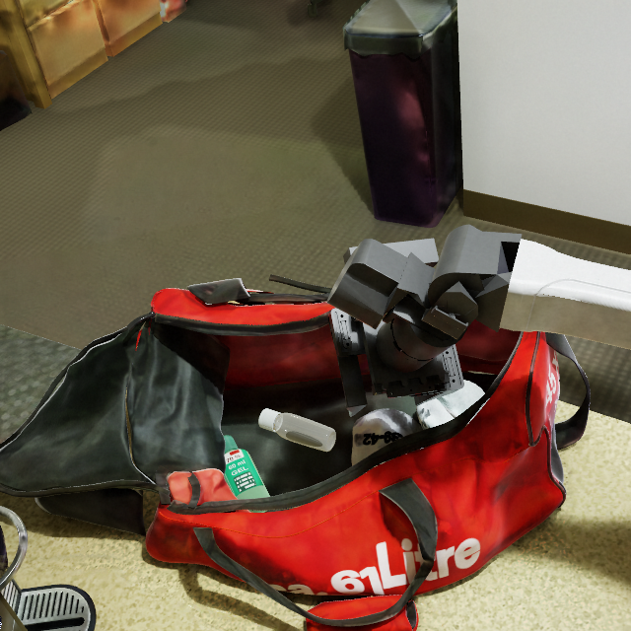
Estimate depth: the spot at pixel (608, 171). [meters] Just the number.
2.44

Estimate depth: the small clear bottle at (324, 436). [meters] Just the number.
1.04

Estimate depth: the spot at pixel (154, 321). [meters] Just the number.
1.01

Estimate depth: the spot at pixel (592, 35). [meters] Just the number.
2.22

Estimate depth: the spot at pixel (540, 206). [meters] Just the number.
2.63

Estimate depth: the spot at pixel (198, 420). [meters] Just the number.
1.02

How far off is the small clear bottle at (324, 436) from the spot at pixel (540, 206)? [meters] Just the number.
1.78

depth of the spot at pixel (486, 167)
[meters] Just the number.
2.65

